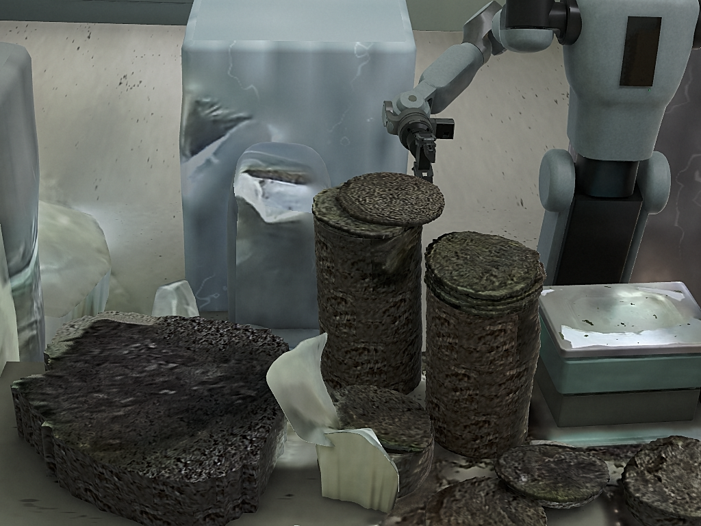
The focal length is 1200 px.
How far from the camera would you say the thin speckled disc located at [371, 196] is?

233 centimetres

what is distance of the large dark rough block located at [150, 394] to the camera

221 centimetres

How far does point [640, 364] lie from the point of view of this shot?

230 centimetres

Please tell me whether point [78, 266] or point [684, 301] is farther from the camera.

point [78, 266]

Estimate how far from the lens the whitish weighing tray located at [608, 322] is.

236 centimetres

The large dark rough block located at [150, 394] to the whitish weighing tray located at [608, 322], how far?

90 centimetres

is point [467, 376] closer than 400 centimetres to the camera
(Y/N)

Y

